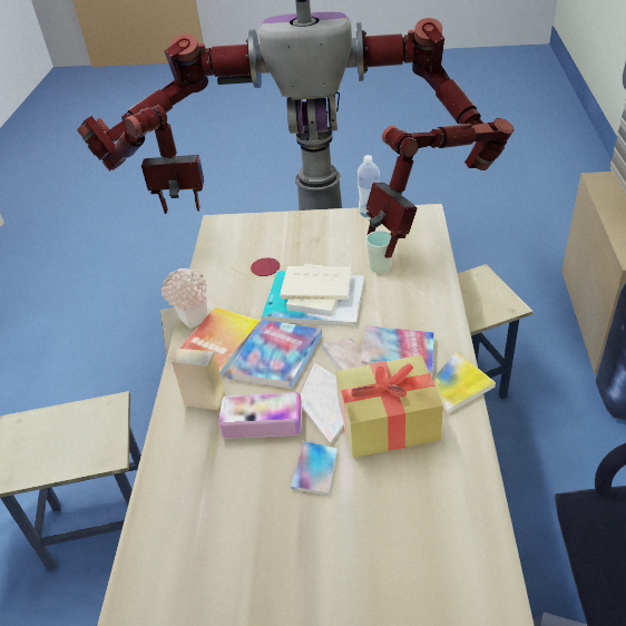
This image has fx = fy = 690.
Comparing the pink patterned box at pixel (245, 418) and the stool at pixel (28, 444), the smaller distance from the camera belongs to the pink patterned box.
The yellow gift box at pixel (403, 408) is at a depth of five feet.
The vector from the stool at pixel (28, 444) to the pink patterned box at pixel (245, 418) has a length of three feet.
